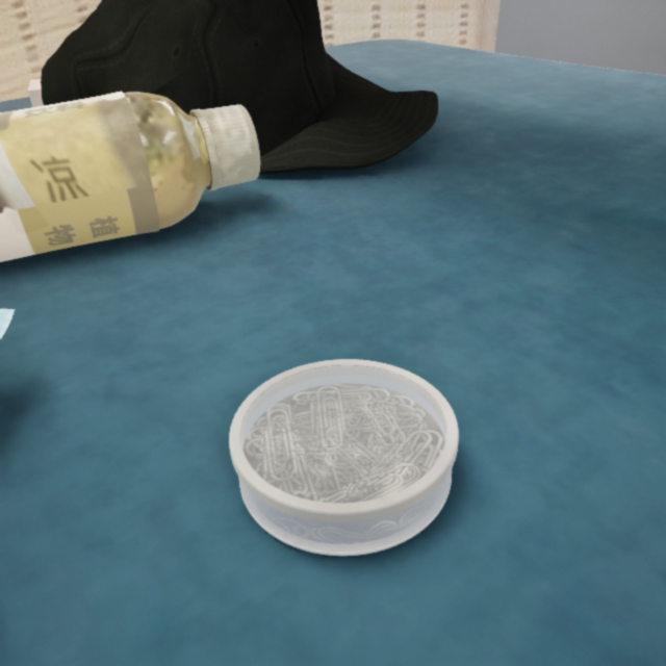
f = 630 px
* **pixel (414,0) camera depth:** 849 mm.
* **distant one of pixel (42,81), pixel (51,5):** Pixel (51,5).
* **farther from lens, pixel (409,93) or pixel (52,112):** Pixel (409,93).
